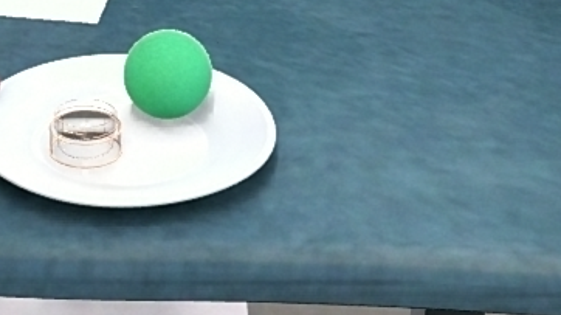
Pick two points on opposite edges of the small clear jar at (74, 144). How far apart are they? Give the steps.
True size ≈ 4.6 cm
Endpoints: (49, 144), (120, 144)
Apparent size = 120 − 49 = 71 px
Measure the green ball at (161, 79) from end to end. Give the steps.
True size ≈ 6.0 cm
Endpoints: (136, 105), (199, 42)
Apparent size = √((199 − 136)² + (105 − 42)²) = 89 px
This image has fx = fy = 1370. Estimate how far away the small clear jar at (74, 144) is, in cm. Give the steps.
Distance from the camera = focal length × true size / apparent size = 1370 × 4.6 / 71 = 88.8 cm
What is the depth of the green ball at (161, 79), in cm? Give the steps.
Distance from the camera = focal length × true size / apparent size = 1370 × 6.0 / 89 = 92.4 cm
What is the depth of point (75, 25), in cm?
108.0
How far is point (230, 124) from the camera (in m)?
0.916
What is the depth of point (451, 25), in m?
1.084
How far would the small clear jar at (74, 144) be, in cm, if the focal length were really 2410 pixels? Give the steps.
Distance from the camera = focal length × true size / apparent size = 2410 × 4.6 / 71 = 156.1 cm
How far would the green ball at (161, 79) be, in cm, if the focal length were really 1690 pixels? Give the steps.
Distance from the camera = focal length × true size / apparent size = 1690 × 6.0 / 89 = 113.9 cm
